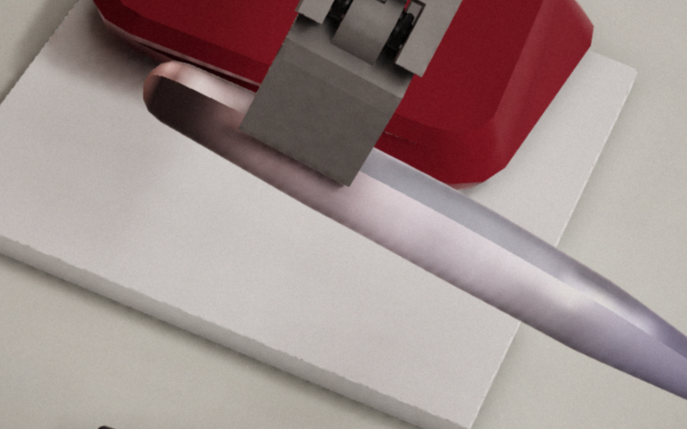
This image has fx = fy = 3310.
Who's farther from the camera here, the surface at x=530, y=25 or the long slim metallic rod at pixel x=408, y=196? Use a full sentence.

Between the surface at x=530, y=25 and the long slim metallic rod at pixel x=408, y=196, the more distant from the lens is the surface at x=530, y=25.

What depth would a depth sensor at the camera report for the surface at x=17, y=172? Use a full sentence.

The distance from the camera to the surface at x=17, y=172 comes out to 1.128 metres.

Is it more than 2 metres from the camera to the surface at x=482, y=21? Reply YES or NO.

NO

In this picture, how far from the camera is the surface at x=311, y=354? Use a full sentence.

The surface at x=311, y=354 has a depth from the camera of 1.094 metres.

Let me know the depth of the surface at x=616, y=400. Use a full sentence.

The image puts the surface at x=616, y=400 at a depth of 1.126 metres.

